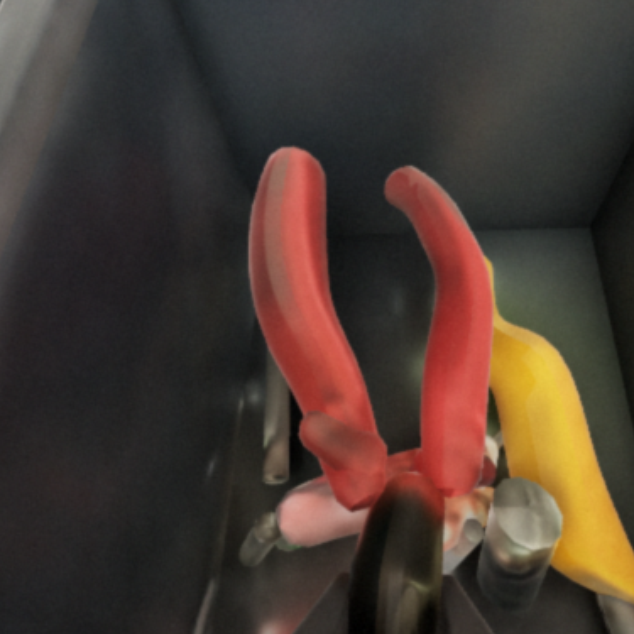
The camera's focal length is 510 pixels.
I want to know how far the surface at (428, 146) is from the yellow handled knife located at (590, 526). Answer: 0.13 m
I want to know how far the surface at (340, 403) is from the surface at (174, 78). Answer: 0.09 m
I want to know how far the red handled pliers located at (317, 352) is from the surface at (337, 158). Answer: 0.10 m
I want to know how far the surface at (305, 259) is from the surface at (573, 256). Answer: 0.13 m
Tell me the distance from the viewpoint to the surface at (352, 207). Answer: 0.20 m
